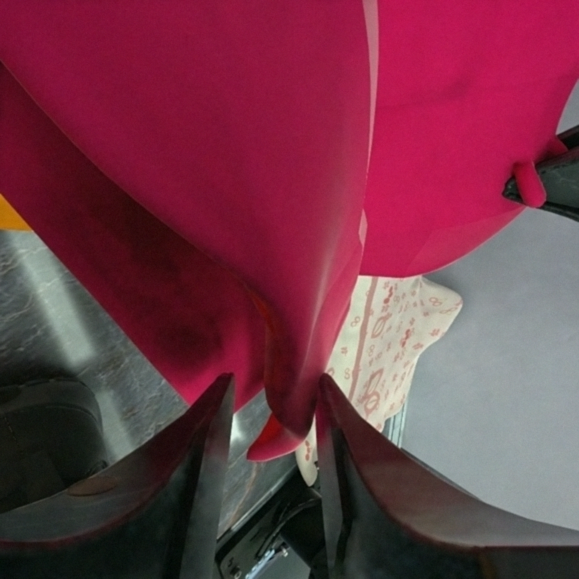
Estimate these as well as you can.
What distance separates the point at <408, 200> from the camera? -> The depth is 193 millimeters.
Can you tell how far the point at <217, 300> is from the camera? -> Close to 129 millimeters.
Roughly how much farther back than the point at <345, 183> is the point at <462, 245>? -> The point at <462, 245> is farther by 157 millimeters.
Quick one: the point at <254, 459> or the point at <150, 380>, which is farther out from the camera? -> The point at <150, 380>, by depth.
Distance between the point at <345, 183> and the point at <156, 319> please -> Somewhere around 69 millimeters.
Camera-to-point at <156, 319> range? -> 111 millimeters, roughly.
